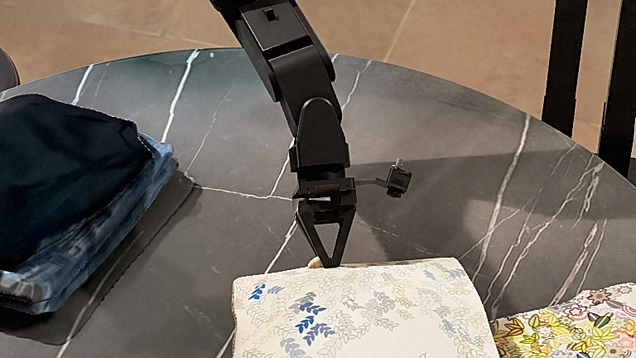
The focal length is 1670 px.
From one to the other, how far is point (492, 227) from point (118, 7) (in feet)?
5.849

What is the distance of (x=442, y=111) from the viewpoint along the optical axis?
2.367 m

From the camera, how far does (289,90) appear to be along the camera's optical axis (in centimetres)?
194.9

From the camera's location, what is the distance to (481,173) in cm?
227.5

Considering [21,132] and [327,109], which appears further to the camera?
[21,132]

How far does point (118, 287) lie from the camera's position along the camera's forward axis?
6.989 feet

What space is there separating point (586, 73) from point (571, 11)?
119.5 cm

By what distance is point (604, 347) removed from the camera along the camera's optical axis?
1944 millimetres

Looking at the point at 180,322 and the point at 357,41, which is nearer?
the point at 180,322

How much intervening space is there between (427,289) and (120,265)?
0.482 meters

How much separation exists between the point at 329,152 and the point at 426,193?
0.346 metres

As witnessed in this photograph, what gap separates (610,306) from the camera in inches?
79.19

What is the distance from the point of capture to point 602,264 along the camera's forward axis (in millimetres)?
2151

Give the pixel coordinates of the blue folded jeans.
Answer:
[40,273]

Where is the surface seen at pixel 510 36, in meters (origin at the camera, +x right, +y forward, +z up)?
(0.426, 3.700, 0.316)

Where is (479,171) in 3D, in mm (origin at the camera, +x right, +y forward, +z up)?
(220, 2279, 11)

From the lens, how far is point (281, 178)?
7.453 feet

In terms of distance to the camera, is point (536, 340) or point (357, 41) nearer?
point (536, 340)
